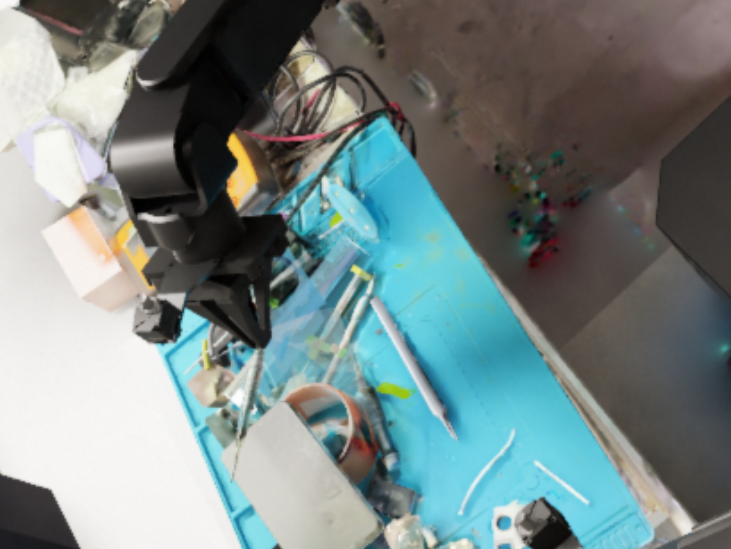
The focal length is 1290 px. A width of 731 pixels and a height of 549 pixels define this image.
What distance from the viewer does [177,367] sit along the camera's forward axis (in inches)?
47.46

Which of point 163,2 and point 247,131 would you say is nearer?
point 247,131

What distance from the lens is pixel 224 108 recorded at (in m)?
0.952

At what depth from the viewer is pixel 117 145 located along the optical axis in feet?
3.023

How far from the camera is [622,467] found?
95.8cm

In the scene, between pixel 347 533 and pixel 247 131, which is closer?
pixel 347 533

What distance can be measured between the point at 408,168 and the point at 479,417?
9.68 inches

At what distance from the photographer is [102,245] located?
1.293 m

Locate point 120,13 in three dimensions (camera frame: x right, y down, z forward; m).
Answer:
(-0.256, -0.273, 1.346)

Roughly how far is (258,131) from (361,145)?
0.122m

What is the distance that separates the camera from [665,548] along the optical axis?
0.597 m

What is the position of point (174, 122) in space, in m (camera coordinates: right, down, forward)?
(-0.134, -0.107, 0.904)

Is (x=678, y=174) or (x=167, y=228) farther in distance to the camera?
(x=678, y=174)

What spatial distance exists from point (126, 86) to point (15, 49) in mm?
164

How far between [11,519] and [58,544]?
57 millimetres

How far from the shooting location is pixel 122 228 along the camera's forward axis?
4.191 feet

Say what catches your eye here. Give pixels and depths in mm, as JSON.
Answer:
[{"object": "grey rectangular slab", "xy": [308, 526], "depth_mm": 1003}]

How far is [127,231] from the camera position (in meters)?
1.273
